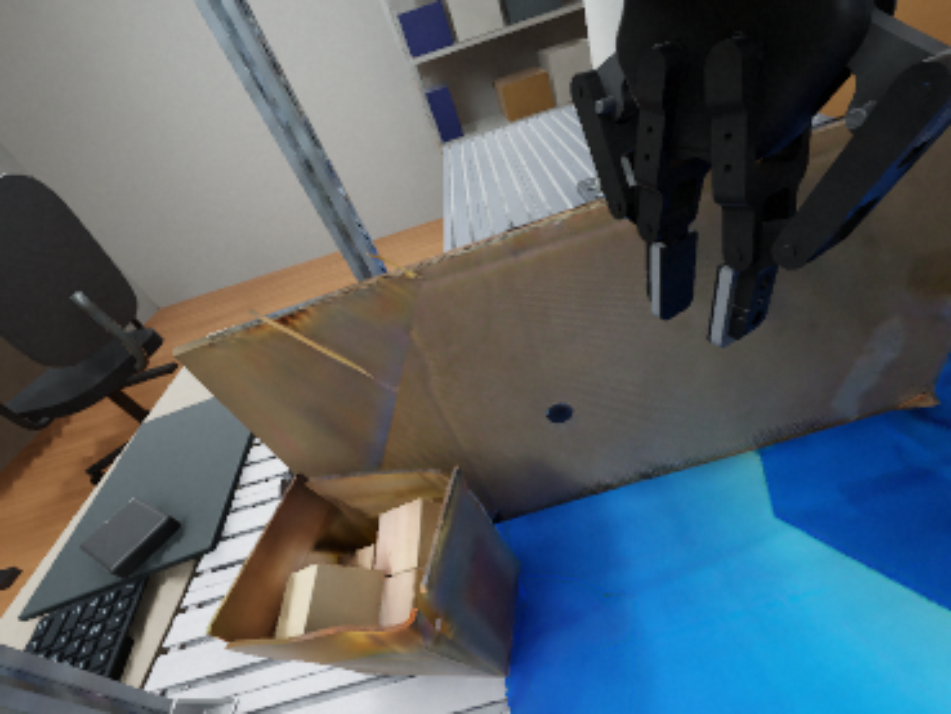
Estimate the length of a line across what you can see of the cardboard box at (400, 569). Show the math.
True span ≈ 21.0 cm
Opposite edges: (242, 566), (520, 573)
Span in the image = √((520 − 242)² + (573 − 566)²) = 278 px
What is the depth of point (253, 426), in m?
0.32
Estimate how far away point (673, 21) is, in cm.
13.6
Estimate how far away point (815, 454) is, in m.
0.42
